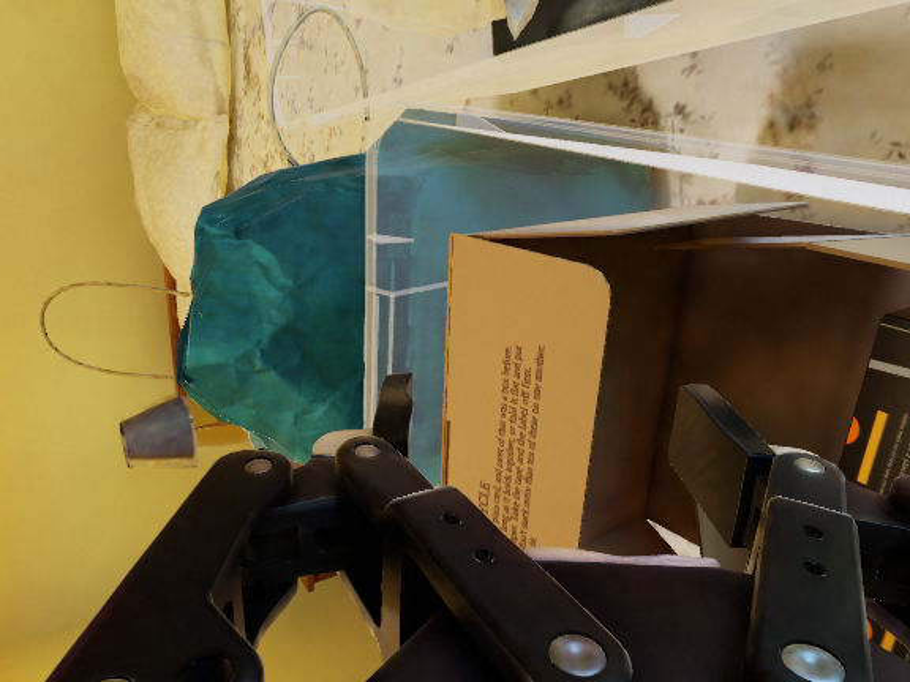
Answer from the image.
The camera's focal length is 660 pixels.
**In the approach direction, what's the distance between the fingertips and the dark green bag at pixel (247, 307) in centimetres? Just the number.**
29.4

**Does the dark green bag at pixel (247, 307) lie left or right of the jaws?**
left

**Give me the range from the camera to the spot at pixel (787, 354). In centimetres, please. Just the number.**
44.8

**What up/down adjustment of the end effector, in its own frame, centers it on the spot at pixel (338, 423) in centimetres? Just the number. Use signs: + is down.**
+17.1

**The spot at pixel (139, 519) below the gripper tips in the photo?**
Yes

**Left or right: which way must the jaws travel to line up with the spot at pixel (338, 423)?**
left

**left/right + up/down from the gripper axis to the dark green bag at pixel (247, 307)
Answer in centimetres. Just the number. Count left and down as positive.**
+16.1, +6.3

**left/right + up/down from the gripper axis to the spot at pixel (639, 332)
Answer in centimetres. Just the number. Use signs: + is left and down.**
-12.3, +8.3

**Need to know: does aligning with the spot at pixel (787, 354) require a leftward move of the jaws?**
No

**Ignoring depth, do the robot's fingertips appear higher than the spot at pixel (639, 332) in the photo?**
No

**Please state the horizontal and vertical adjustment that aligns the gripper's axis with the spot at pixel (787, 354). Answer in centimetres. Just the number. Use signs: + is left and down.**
-21.5, +8.6

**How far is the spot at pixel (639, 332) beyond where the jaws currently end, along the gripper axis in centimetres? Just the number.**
29.8

